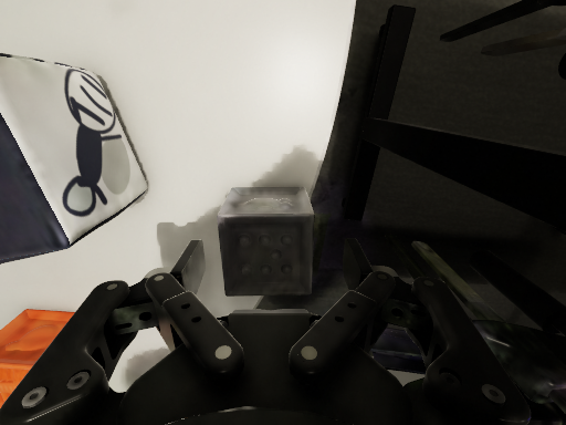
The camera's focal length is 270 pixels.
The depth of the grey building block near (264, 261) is 164 millimetres.
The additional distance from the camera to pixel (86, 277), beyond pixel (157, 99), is 50 millimetres.
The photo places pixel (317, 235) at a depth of 1038 millimetres.
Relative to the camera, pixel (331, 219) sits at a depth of 1015 millimetres.
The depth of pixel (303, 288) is 170 millimetres.
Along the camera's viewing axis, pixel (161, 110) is 178 millimetres out.
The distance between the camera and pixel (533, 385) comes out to 149 millimetres.
